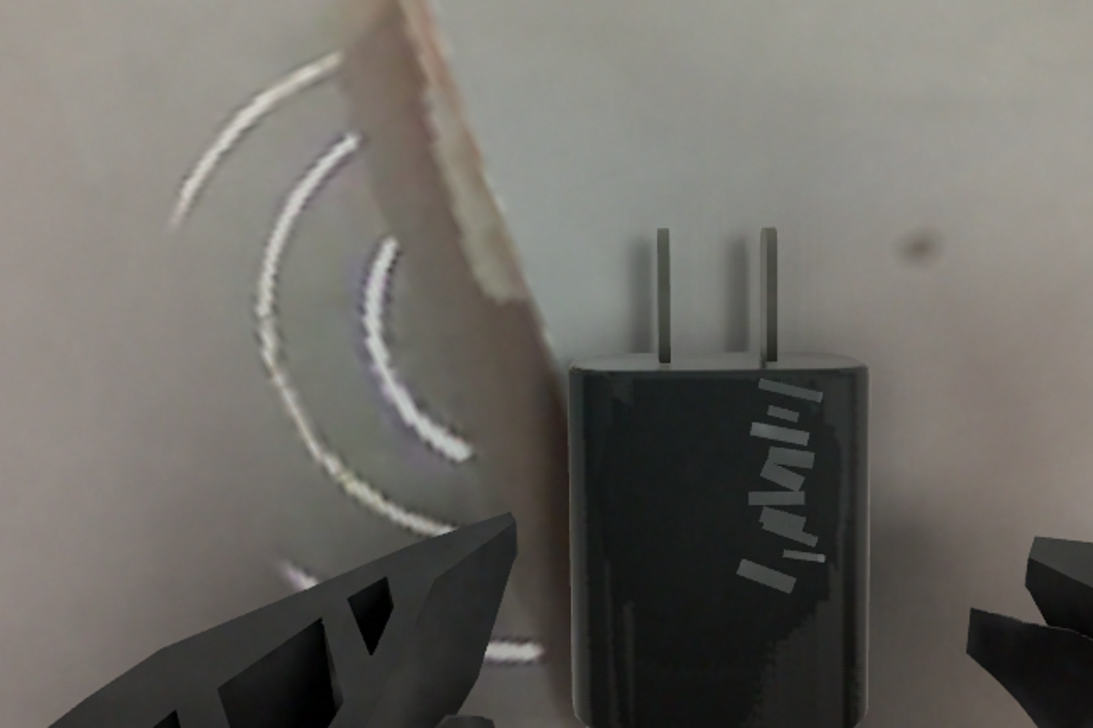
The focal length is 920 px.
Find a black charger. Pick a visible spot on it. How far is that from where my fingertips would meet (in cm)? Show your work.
Where the fingertips would meet: pixel (753, 598), depth ≈ 9.7 cm
Black charger: pixel (761, 543), depth ≈ 10.3 cm
Ahead = object depth - fingertip depth = 10.3 - 9.7 = 0.6 cm
Right of the fingertips ≈ 0.2 cm
Down from the fingertips ≈ -0.4 cm
Total distance = √(ahead² + right² + down²) = √(0.6² + 0.2² + (-0.4)²) = 0.7 cm
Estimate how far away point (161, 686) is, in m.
0.062
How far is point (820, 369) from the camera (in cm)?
10.3
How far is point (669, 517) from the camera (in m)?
0.103
